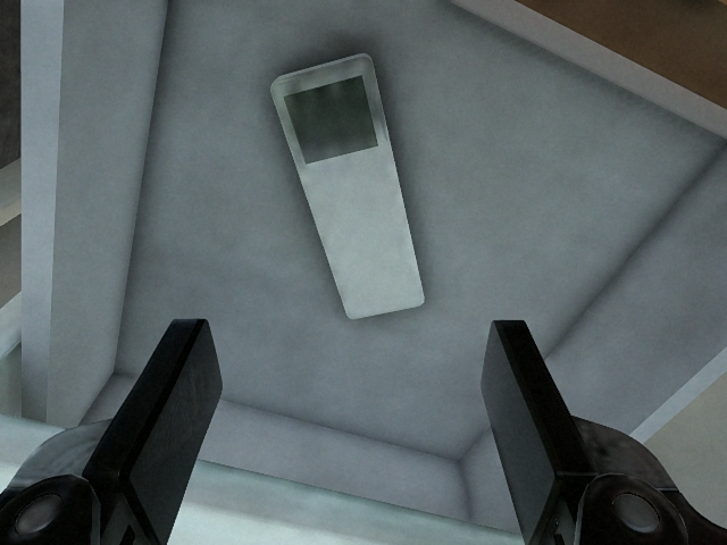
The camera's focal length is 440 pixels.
Question: farther from camera: the point at [240, 451] or the point at [327, 194]?
Answer: The point at [240, 451].

Question: What's farther from the viewpoint: the white remote control seen at [332, 162] or the point at [290, 204]?
Answer: The point at [290, 204].

Question: depth of the point at [167, 293] relative to the point at [247, 91], how much more
In millimeters, please.
Answer: Roughly 55 millimeters.

Question: Tell me the distance from the camera to the point at [214, 115]. In millimeters, please.
Answer: Roughly 195 millimeters.

Question: What's the 3D distance the white remote control seen at [332, 162] to the point at [167, 293]? In millimeters, please.
Answer: Roughly 125 millimeters.

